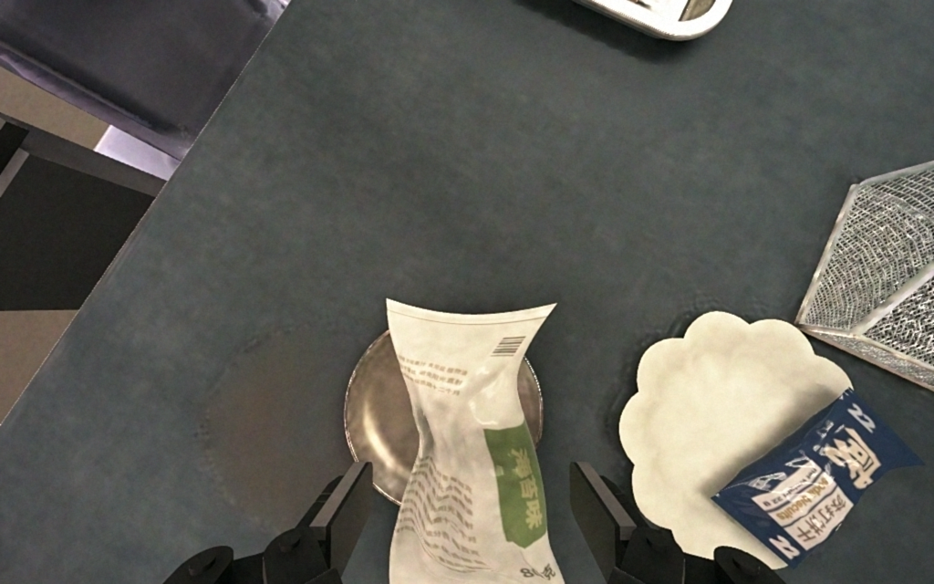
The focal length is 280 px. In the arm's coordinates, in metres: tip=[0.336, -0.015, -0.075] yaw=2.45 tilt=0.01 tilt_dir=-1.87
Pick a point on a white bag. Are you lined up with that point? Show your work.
White bag: pixel (482, 510)
Spot straight below the gripper: (470, 454)
Error right in the picture ≈ 0.006 m
Error up in the picture ≈ -0.030 m
Picture right, in the arm's axes = (cos(yaw), sin(yaw)) = (cos(2.45), sin(2.45)) = (-0.770, 0.638)
Picture up, in the arm's axes = (-sin(yaw), cos(yaw)) = (-0.638, -0.770)
Move = error right × picture right + error up × picture up = 0.006 × (-0.770, 0.638) + (-0.030) × (-0.638, -0.770) = (0.015, 0.027) m
Target = tip + move = (0.336, -0.015) + (0.015, 0.027) = (0.351, 0.012) m
Length of the move = √(0.015² + 0.027²) = 0.031 m
Lined up (within 0.02 m)? 0.031 ≥ 0.02, so no
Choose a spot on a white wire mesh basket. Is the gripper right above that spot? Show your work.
White wire mesh basket: pixel (900, 363)
Spot straight below the gripper: (470, 454)
Error right in the picture ≈ 0.288 m
Error up in the picture ≈ 0.037 m
Picture right, in the arm's axes = (cos(yaw), sin(yaw)) = (cos(2.45), sin(2.45)) = (-0.770, 0.638)
Picture up, in the arm's axes = (-sin(yaw), cos(yaw)) = (-0.638, -0.770)
Move = error right × picture right + error up × picture up = 0.288 × (-0.770, 0.638) + 0.037 × (-0.638, -0.770) = (-0.245, 0.155) m
Target = tip + move = (0.336, -0.015) + (-0.245, 0.155) = (0.091, 0.140) m
Length of the move = √((-0.245)² + 0.155²) = 0.290 m
Lined up (within 0.02 m)? 0.290 ≥ 0.02, so no
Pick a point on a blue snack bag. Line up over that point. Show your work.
Blue snack bag: pixel (799, 477)
Spot straight below the gripper: (470, 454)
Error right in the picture ≈ 0.205 m
Error up in the picture ≈ -0.031 m
Picture right, in the arm's axes = (cos(yaw), sin(yaw)) = (cos(2.45), sin(2.45)) = (-0.770, 0.638)
Picture up, in the arm's axes = (-sin(yaw), cos(yaw)) = (-0.638, -0.770)
Move = error right × picture right + error up × picture up = 0.205 × (-0.770, 0.638) + (-0.031) × (-0.638, -0.770) = (-0.138, 0.155) m
Target = tip + move = (0.336, -0.015) + (-0.138, 0.155) = (0.198, 0.140) m
Length of the move = √((-0.138)² + 0.155²) = 0.208 m
Lined up before the move (within 0.02 m)? 0.208 ≥ 0.02, so no
